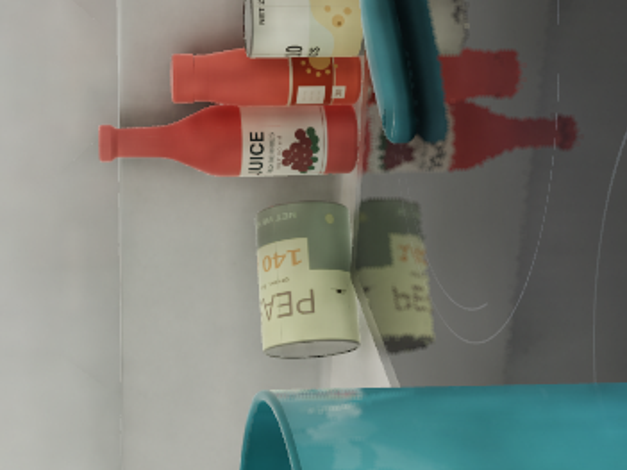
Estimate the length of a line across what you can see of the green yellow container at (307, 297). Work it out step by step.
Physical size ~ 6.9 cm
Edge pixels: (299, 202), (312, 356)
Size in pixels = sqrt((312 - 299)**2 + (356 - 202)**2) = 155 px
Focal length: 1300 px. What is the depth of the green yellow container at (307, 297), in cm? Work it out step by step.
Depth = focal length * physical size / size in pixels = 1300 * 6.9 / 155 = 57.9 cm
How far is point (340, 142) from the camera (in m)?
0.549
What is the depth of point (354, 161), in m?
0.554
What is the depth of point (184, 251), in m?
0.597
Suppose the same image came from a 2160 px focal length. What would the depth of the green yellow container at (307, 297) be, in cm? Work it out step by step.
Depth = focal length * physical size / size in pixels = 2160 * 6.9 / 155 = 96.2 cm
